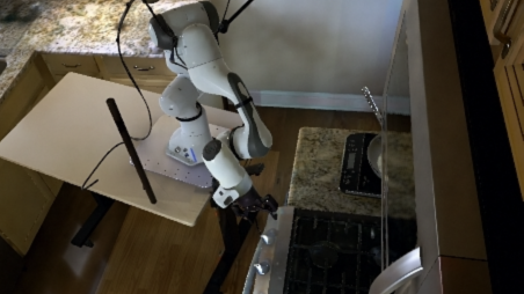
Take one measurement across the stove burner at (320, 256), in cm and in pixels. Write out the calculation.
True size ≈ 9.0 cm
Edges: (310, 256), (337, 256)
Apparent size = 337 − 310 = 27 px
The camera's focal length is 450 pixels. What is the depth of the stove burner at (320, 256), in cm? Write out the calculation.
Depth = focal length × true size ÷ apparent size = 450 × 9.0 ÷ 27 = 150.0 cm
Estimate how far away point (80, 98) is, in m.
2.257
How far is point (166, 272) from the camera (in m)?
2.576
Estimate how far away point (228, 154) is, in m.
1.289
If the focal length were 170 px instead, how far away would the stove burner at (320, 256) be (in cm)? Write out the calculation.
Depth = focal length × true size ÷ apparent size = 170 × 9.0 ÷ 27 = 56.7 cm
